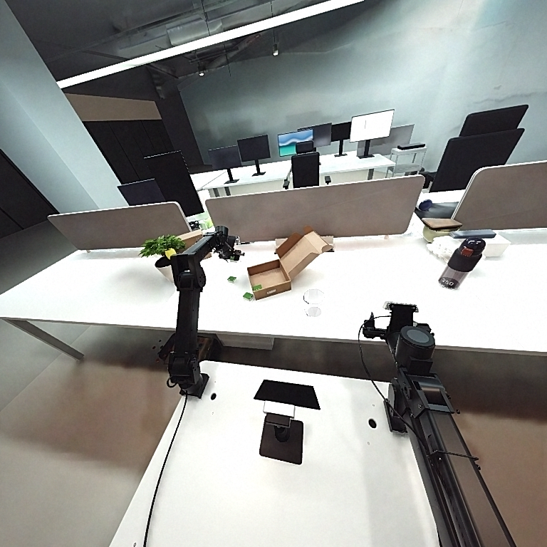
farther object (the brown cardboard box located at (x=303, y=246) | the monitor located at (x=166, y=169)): monitor
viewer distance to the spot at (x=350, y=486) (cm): 40.2
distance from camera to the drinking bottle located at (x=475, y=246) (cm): 63.7
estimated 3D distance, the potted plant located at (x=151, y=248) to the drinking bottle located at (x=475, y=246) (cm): 137.4
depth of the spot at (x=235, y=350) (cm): 150.7
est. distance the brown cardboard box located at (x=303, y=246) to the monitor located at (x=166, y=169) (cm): 127.6
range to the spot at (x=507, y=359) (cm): 117.6
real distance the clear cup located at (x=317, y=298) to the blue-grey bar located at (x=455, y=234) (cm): 77.0
